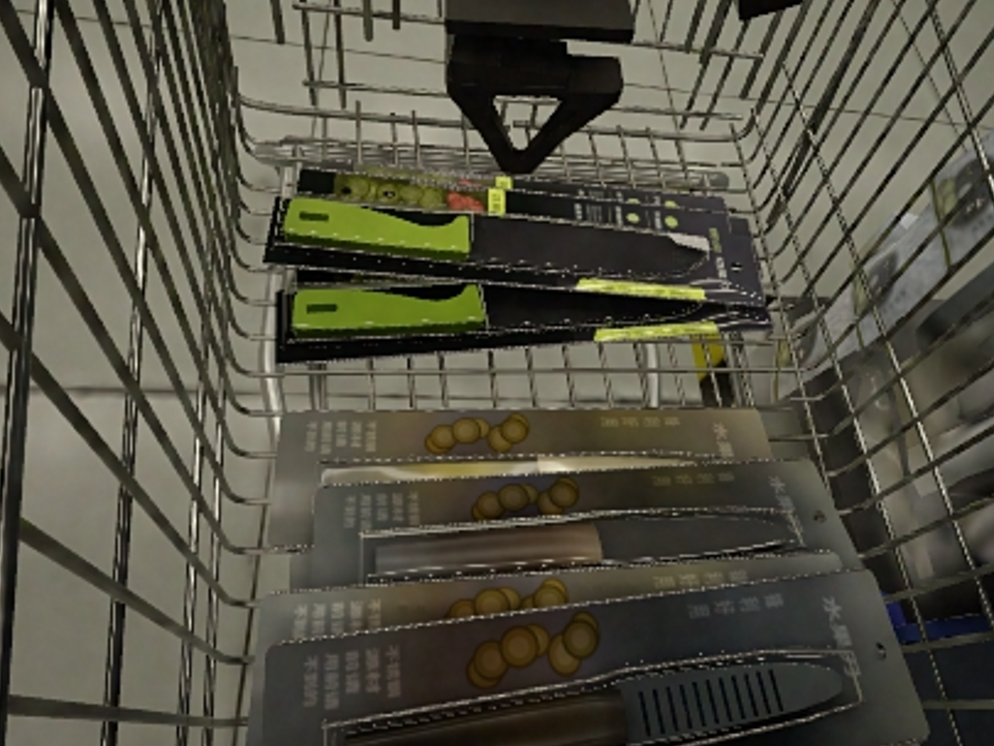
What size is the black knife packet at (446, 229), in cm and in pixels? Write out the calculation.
Physical size ≈ 32.9 cm
Edges: (272, 215), (755, 255)
Apparent size = √((755 − 272)² + (255 − 215)²) = 485 px
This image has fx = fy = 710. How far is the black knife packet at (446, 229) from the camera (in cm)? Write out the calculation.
Distance = focal length × physical size / apparent size = 710 × 32.9 / 485 = 48.2 cm
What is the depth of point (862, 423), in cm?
83.4
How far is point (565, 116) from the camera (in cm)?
29.2
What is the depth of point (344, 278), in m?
0.453
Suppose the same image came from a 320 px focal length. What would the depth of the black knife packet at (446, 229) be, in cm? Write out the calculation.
Distance = focal length × physical size / apparent size = 320 × 32.9 / 485 = 21.7 cm
